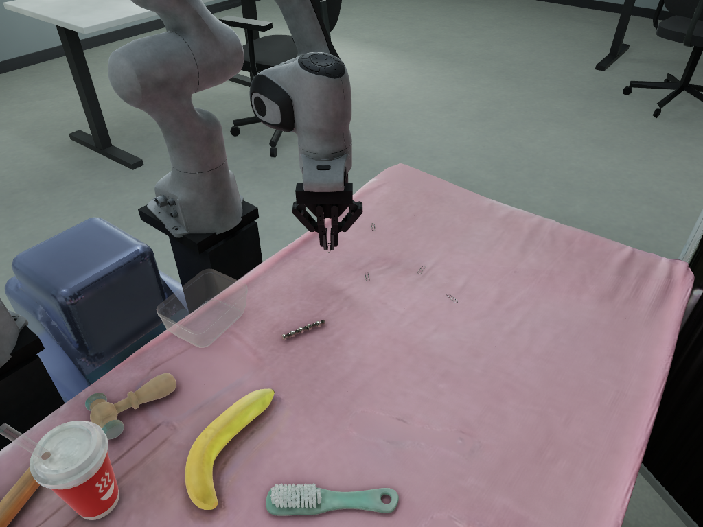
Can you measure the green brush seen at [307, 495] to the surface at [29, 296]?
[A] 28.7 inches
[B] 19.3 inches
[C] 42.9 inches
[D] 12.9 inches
[A]
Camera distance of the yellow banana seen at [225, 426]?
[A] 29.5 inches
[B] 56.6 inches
[A]
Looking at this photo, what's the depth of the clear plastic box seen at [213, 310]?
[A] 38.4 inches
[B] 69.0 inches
[A]
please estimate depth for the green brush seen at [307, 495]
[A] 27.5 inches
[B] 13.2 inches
[A]
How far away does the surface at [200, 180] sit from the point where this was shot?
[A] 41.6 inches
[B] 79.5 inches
[A]
